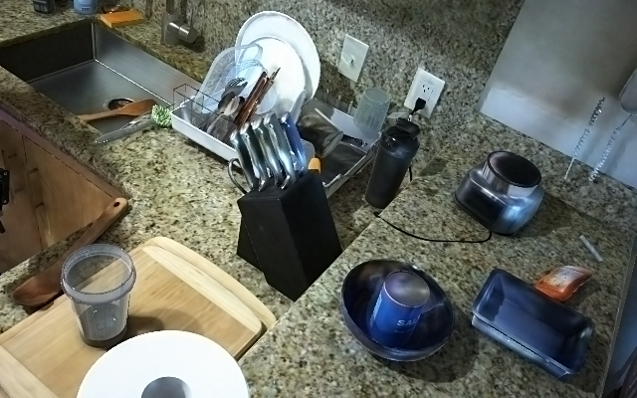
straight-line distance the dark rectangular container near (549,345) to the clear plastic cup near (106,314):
29.4 in
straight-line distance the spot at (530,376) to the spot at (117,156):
38.8 in
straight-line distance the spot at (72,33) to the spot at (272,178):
41.8 in
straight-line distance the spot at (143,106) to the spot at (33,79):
13.7 in
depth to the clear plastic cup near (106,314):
32.0 in
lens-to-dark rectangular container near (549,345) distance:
38.0 in
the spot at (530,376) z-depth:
35.8 in
